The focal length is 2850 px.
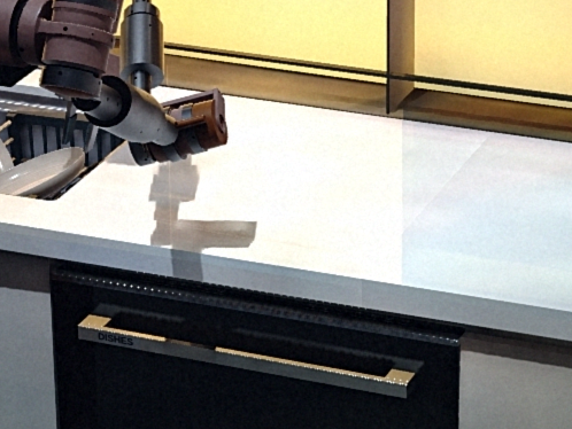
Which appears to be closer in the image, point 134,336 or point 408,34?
point 134,336

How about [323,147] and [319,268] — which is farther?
[323,147]

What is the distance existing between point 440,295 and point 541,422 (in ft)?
0.71

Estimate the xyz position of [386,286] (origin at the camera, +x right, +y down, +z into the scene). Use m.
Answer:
(0.132, 0.094, 3.737)

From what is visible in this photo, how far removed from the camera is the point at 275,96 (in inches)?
171.70

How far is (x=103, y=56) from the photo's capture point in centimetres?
341.3

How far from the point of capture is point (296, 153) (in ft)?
13.62

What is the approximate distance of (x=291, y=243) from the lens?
12.637 feet

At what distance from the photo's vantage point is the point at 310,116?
4286 millimetres

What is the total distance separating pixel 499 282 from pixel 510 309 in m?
0.06

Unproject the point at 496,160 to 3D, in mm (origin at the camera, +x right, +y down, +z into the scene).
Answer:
(304, -79, 4122)

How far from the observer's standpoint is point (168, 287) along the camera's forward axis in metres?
3.89

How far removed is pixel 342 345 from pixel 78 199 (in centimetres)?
45.8

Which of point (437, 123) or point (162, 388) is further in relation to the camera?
point (437, 123)

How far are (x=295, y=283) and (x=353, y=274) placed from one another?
0.08 metres

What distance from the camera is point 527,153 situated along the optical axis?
13.602ft

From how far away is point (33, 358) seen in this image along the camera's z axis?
4012 millimetres
